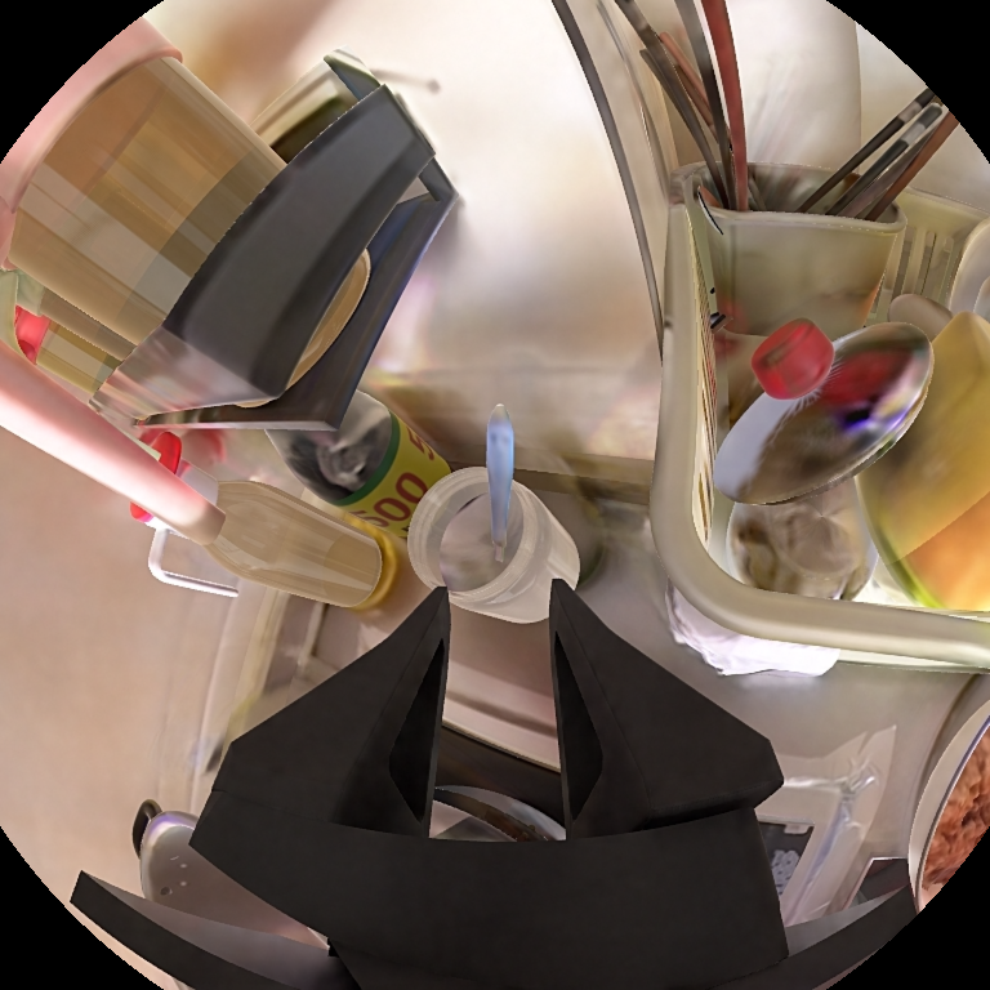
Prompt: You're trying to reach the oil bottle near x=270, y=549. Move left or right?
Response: left

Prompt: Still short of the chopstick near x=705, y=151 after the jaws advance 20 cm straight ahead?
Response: no

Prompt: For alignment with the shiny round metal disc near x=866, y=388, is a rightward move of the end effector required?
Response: yes

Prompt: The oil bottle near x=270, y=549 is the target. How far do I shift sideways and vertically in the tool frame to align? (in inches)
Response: 6.8 in to the left and 3.5 in down

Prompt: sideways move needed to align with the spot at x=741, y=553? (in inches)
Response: 5.2 in to the right

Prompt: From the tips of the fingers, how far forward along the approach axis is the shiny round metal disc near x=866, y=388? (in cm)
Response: 5.2 cm

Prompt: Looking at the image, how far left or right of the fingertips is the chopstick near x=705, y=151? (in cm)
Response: 10.7 cm to the right

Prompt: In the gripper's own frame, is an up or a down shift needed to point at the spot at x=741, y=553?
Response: down

